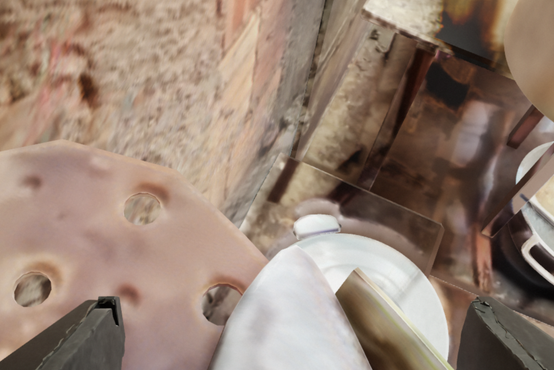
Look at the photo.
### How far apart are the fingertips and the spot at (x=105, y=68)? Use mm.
Distance is 351 millimeters.

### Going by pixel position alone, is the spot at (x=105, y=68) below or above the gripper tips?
The spot at (x=105, y=68) appears above the gripper tips in the frame.

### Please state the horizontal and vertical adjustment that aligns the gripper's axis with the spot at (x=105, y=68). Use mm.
It's 123 millimeters to the left and 80 millimeters down.

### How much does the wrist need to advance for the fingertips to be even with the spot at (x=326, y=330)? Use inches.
0.4 inches or so.

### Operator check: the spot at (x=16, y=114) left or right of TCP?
left

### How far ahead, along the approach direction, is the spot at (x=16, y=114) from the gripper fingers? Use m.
0.227 meters or so.

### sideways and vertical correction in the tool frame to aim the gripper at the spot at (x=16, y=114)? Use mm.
To center the spot at (x=16, y=114) on the tool axis, the gripper moves 146 millimeters to the left and 71 millimeters down.

